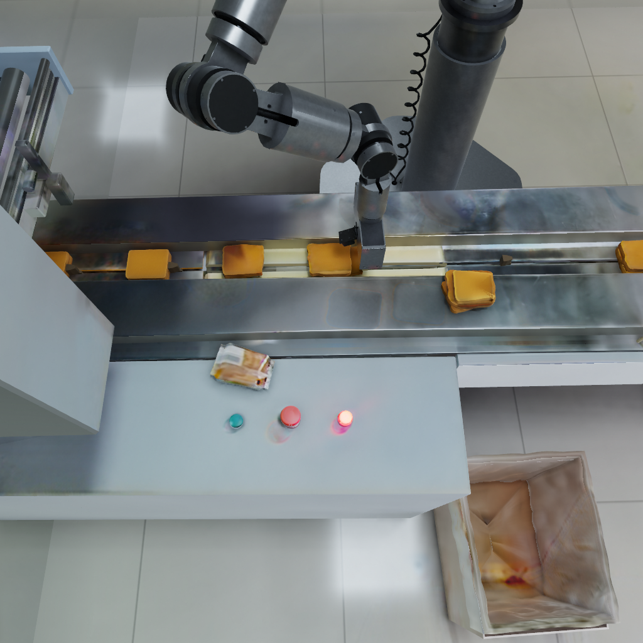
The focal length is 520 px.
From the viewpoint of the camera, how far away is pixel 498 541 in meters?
1.57

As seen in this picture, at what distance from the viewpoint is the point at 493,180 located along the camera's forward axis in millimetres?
1676

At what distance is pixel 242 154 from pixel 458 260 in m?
1.38

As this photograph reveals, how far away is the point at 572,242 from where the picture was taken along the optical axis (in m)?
1.13

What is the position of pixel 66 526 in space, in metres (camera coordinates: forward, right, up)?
(1.626, -0.793, -0.637)

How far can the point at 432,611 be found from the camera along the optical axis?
5.012ft

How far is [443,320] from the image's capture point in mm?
1017

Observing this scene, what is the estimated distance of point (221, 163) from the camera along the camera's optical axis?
7.182 feet

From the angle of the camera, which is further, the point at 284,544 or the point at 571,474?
the point at 284,544

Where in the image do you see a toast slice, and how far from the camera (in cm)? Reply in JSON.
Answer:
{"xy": [237, 259], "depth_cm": 108.9}

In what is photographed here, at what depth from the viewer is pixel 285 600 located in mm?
1541

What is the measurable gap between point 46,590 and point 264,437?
1091 mm

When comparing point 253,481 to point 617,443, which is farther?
point 617,443

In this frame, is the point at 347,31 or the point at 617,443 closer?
the point at 617,443

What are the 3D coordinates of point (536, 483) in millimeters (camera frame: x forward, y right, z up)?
(1548, 636, -478)

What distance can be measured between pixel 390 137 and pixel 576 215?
0.52 m

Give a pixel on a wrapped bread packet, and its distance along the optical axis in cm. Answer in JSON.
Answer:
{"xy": [237, 370], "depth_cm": 99.2}

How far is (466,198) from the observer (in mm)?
1132

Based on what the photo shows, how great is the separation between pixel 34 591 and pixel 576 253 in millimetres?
1743
